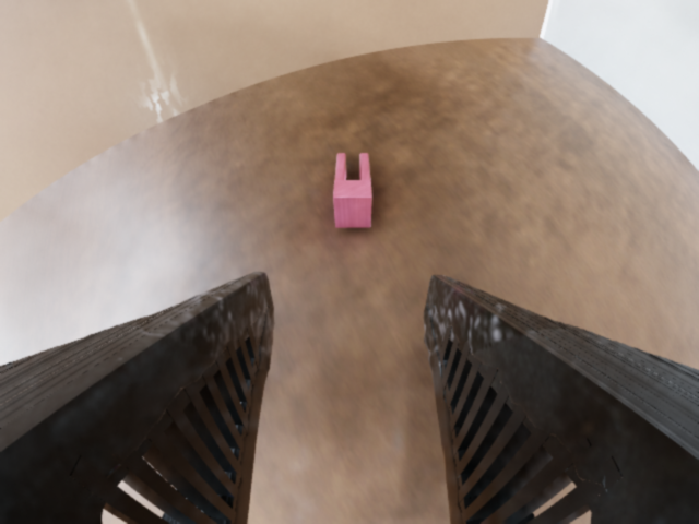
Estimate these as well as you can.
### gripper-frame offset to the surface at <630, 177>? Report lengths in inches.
right 7.7, up 0.7 and forward 4.2

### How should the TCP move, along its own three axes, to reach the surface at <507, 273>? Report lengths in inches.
right 2.6, down 0.9 and forward 1.8

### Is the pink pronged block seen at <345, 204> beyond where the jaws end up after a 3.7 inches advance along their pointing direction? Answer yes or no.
No

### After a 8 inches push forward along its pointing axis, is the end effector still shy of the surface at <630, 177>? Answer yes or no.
No

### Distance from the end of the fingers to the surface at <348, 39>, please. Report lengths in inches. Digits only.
8.9

